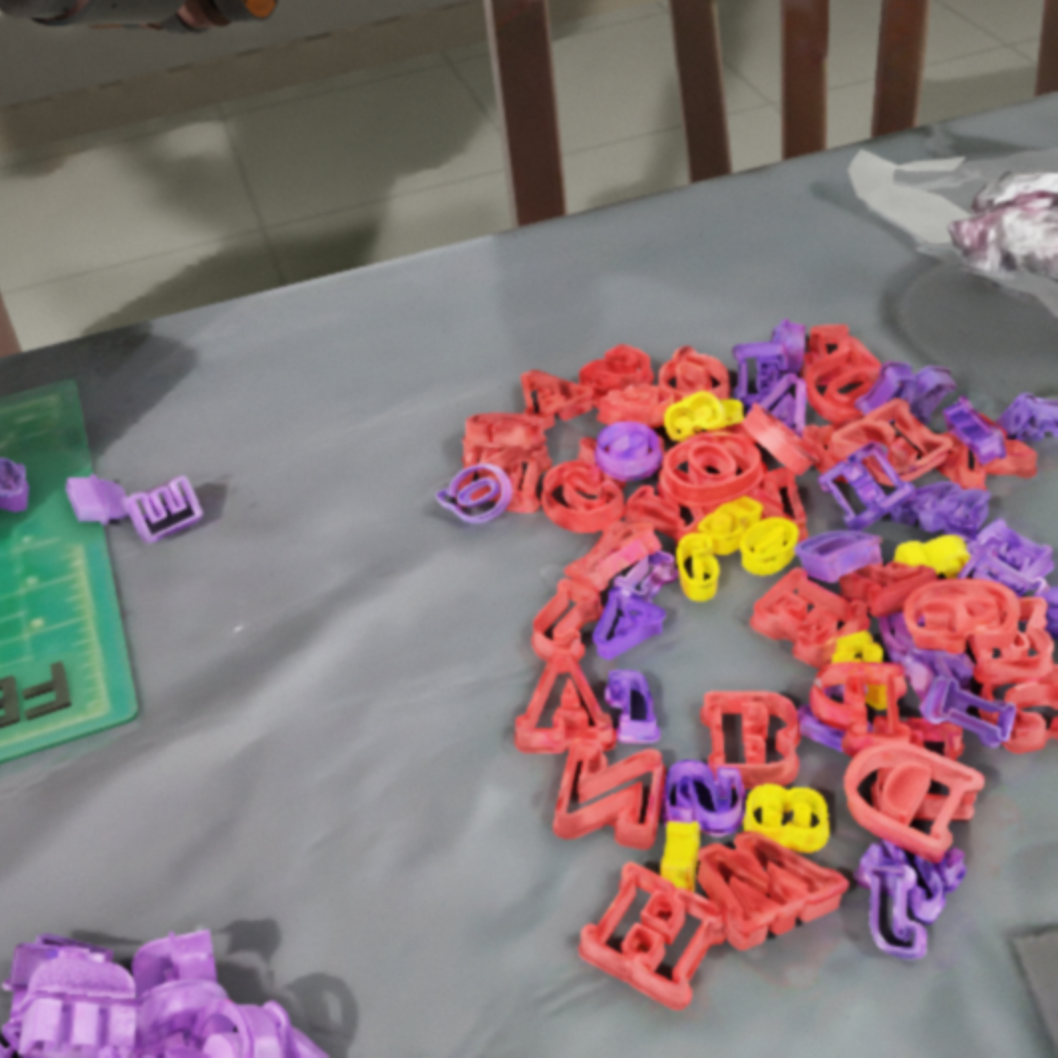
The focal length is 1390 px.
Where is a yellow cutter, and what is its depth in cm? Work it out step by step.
Location: (671, 418)
Edge pixels: (666, 426), (721, 405)
Apparent size = √((721 − 666)² + (426 − 405)²) = 59 px
Real size ≈ 2.4 cm
Distance = focal length × real size / apparent size = 1390 × 2.4 / 59 = 56.5 cm
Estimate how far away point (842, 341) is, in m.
0.58
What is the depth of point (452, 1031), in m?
0.40
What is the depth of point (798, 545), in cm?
51.2
